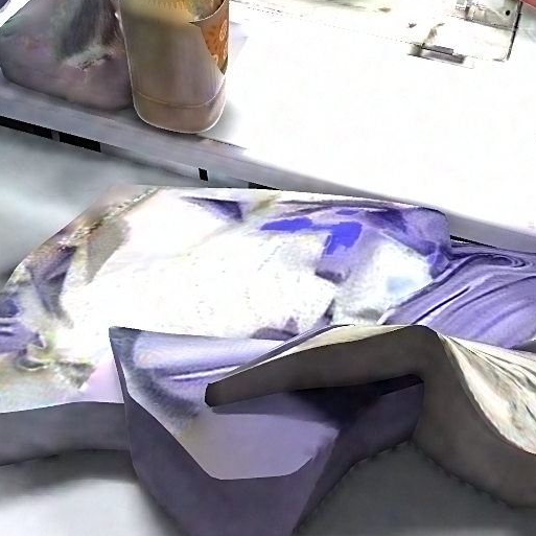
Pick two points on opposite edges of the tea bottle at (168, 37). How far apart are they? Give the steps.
Real size ≈ 9.6 cm
Edge pixels: (124, 36), (228, 39)
Apparent size = √((228 - 124)² + (39 - 36)²) = 104 px
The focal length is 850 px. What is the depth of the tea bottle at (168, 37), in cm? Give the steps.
Distance from the camera = focal length · real size / apparent size = 850 · 9.6 / 104 = 78.5 cm
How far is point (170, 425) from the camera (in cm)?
55.3
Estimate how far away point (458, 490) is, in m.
0.66
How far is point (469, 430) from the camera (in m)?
0.58
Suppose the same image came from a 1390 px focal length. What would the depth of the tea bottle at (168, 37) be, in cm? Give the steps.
Distance from the camera = focal length · real size / apparent size = 1390 · 9.6 / 104 = 128.3 cm
